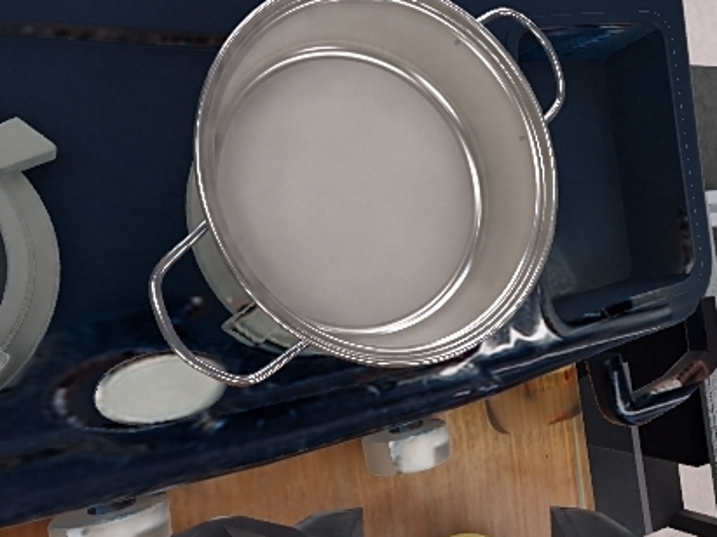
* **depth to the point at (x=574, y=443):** 29.3 cm
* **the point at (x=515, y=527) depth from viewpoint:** 27.9 cm
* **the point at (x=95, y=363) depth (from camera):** 19.1 cm
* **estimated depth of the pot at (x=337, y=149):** 20.6 cm
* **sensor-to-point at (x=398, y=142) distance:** 21.4 cm
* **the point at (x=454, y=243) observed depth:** 21.8 cm
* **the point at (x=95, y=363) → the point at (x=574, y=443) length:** 19.7 cm
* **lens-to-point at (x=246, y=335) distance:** 19.4 cm
